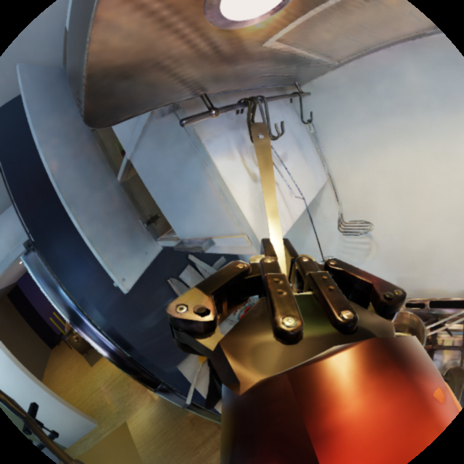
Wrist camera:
### how to center the jaws on the hanging kitchen utensil at (325, 160)? left or right, up or down, how much
[a] 0.156 m left and 0.084 m up [b] 0.156 m right and 0.084 m up [c] 0.156 m left and 0.084 m down [d] 0.156 m right and 0.084 m down
b

### Would a 0.19 m advance of the TCP along its approach vector fall short of the hanging kitchen utensil at (325, 160)?
[a] Yes [b] No
a

